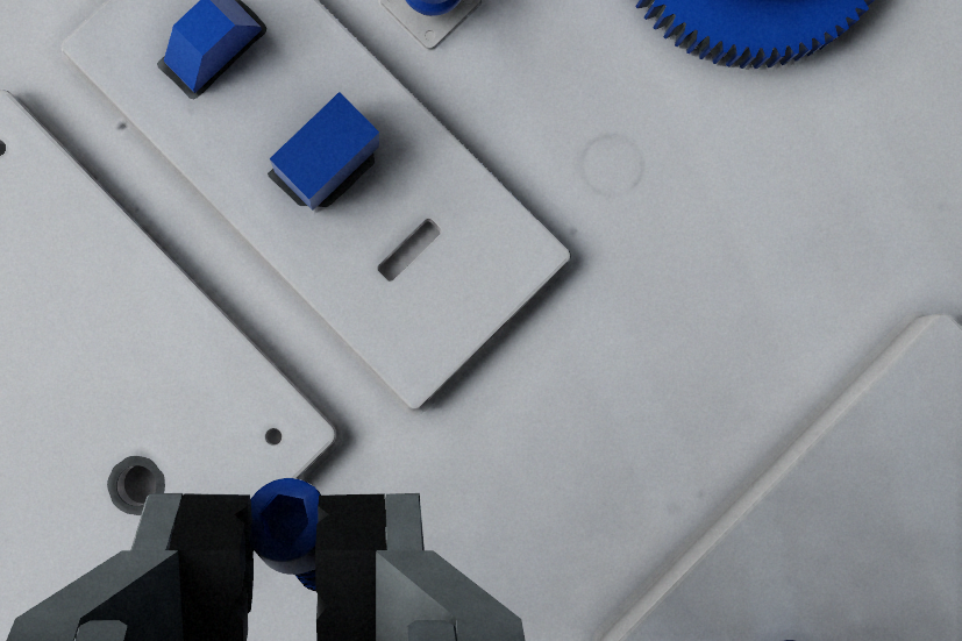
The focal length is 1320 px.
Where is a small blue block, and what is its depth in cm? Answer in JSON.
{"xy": [190, 51], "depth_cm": 28.5}
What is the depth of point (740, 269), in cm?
30.2
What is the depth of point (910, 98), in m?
0.31
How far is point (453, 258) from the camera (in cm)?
29.4
